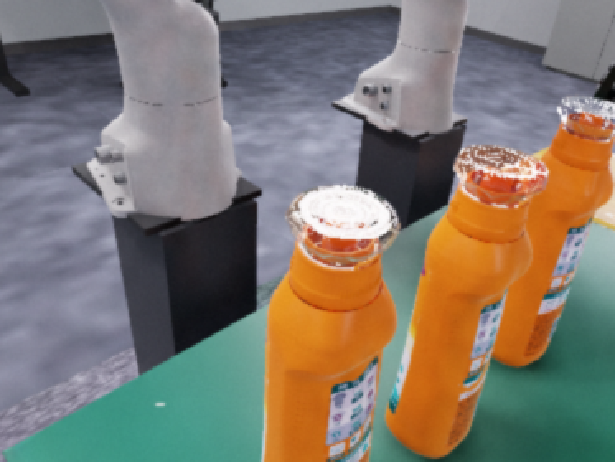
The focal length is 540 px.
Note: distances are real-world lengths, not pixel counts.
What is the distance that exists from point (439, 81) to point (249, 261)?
1.511 feet

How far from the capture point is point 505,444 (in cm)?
50.5

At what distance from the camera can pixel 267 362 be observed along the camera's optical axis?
339 millimetres

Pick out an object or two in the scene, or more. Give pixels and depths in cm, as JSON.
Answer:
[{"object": "orange bottle", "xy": [493, 251], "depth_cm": 36.4}]

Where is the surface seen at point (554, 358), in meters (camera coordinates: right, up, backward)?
(0.287, -0.148, -0.605)

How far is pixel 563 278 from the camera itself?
52.6 cm

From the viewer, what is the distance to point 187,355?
585 mm

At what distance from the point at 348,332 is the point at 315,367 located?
1.10 inches

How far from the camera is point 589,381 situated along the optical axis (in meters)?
0.577

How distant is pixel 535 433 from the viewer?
1.696 feet

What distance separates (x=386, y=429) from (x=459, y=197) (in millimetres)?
259

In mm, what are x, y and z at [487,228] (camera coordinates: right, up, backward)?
(123, 1, -362)

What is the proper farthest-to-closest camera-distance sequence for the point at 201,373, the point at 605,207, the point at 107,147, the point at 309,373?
the point at 605,207 > the point at 107,147 > the point at 201,373 > the point at 309,373

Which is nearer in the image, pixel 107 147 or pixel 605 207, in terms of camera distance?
pixel 107 147

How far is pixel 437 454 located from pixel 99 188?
1.710 ft

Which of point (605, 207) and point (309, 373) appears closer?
point (309, 373)

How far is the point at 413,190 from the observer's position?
3.264 feet

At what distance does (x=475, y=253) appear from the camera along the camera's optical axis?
14.44 inches
